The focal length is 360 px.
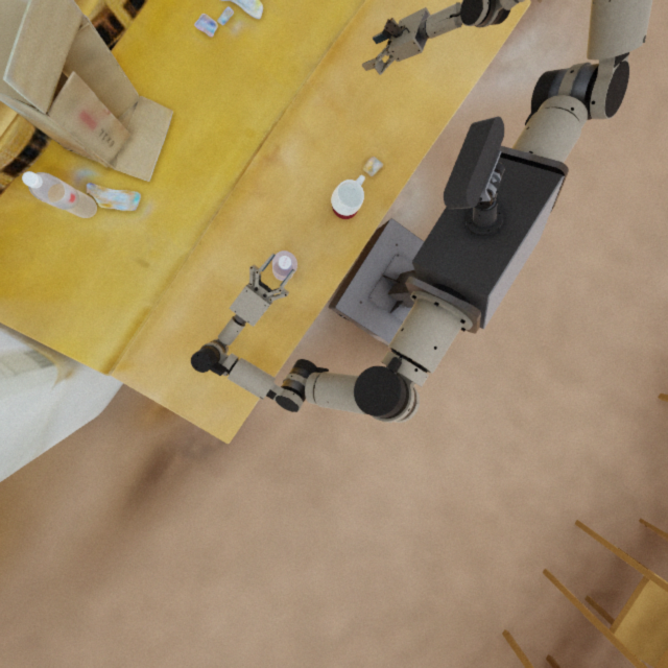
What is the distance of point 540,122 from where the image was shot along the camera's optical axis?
79.8 centimetres

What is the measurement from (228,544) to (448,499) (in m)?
1.293

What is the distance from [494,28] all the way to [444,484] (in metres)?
2.149

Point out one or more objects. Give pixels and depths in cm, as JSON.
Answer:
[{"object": "white ceramic mug", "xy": [350, 203], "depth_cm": 116.6}, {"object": "water bottle", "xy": [72, 201], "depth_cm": 89.2}]

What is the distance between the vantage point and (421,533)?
2.135 m

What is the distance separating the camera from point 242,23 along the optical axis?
3.387 ft

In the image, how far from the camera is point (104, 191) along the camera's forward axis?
1.009m

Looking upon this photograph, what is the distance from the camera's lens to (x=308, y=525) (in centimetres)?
202.1

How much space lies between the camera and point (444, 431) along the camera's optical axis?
2105 mm

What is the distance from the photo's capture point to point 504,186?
2.431ft

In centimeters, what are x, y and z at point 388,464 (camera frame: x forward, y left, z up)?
(206.8, -31.8, -76.0)

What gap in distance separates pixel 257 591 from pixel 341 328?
1554mm

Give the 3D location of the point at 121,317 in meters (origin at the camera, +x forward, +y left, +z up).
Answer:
(1.044, 0.622, 0.047)

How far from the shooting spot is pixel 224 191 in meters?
1.061

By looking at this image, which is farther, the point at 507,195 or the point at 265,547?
the point at 265,547

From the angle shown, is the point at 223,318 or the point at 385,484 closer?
the point at 223,318

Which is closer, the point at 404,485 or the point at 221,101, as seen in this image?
the point at 221,101

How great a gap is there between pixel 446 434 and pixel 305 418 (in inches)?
33.26
